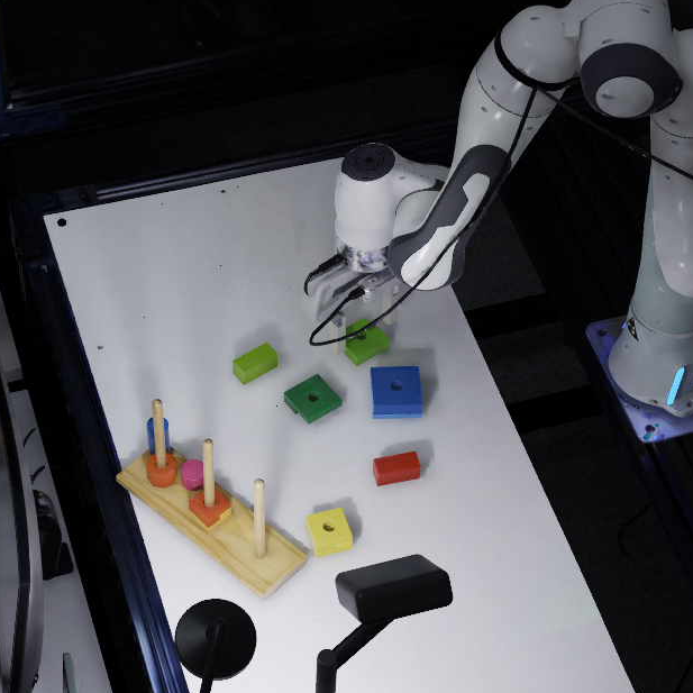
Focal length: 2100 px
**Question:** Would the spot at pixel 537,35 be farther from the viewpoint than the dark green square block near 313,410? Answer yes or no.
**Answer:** No

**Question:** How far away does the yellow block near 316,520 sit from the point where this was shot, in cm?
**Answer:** 280

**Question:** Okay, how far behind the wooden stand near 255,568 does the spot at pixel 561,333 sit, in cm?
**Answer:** 158

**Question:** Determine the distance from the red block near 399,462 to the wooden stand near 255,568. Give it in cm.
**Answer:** 26

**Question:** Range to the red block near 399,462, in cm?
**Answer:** 287

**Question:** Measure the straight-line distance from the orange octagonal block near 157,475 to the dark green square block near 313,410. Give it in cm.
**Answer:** 25

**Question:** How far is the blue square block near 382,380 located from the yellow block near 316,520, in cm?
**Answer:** 26

